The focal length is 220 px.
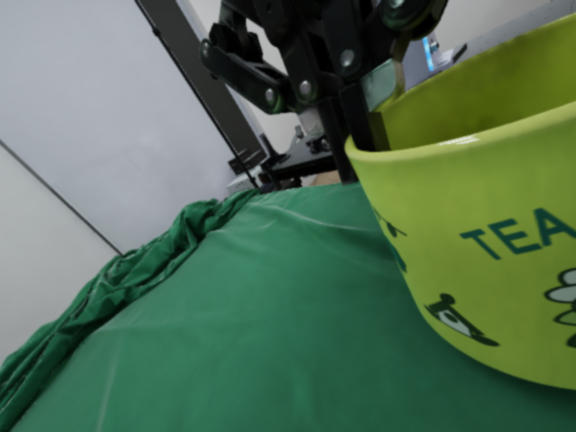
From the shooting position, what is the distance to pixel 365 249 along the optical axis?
22.6cm

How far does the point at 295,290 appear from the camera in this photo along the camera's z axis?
223mm

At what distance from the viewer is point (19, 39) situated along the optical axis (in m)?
1.071

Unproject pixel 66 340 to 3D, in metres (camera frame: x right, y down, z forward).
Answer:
(-0.379, 0.212, 0.357)

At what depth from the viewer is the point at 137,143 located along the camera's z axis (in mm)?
1420

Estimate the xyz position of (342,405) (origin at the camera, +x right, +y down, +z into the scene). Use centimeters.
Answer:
(3.0, 10.9, 13.0)

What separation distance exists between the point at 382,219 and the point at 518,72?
0.080 metres

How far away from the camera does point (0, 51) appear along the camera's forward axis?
3.340 ft

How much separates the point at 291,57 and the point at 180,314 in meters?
0.321

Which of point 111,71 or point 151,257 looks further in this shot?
point 111,71

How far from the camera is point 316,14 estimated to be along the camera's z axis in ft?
0.318

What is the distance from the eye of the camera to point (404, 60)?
1.230 ft

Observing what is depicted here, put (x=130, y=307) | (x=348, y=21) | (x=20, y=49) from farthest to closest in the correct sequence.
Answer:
(x=20, y=49)
(x=130, y=307)
(x=348, y=21)

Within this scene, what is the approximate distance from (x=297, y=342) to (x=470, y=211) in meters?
0.160

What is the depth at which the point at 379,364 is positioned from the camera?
13.6cm

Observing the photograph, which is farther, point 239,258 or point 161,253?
point 161,253

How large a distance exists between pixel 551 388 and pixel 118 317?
1.711ft

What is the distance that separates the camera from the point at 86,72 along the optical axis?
126.1 centimetres

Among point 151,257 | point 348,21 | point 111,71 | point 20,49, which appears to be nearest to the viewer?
point 348,21

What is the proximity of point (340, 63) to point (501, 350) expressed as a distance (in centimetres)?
11.3

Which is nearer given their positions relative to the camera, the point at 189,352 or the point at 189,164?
the point at 189,352

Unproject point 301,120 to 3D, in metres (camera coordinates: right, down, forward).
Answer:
(0.005, -0.044, 0.104)

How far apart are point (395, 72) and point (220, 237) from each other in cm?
42.1
